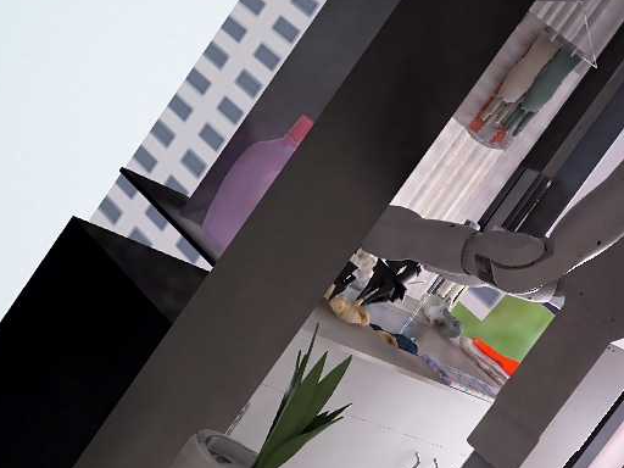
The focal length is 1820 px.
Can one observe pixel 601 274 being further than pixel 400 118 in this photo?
Yes

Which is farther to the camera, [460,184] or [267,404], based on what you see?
[460,184]

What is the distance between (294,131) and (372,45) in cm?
58.8

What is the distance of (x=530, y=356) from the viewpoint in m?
4.107

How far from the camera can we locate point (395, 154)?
3.615 metres

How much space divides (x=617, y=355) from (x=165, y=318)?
3.305 ft

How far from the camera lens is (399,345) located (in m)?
4.351

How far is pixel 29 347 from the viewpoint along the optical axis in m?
4.146

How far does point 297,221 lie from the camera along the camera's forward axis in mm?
3557

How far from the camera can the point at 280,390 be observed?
3.967 metres

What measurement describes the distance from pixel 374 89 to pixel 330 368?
0.796 m

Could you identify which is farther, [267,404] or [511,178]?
[511,178]

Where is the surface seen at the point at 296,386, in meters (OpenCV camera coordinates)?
(-0.029, 0.292, 3.472)

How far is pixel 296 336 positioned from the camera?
390.0 cm

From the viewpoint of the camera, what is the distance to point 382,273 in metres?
4.224

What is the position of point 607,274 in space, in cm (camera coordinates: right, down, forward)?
(65.7, 9.1, 404.5)

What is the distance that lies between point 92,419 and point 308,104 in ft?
2.798
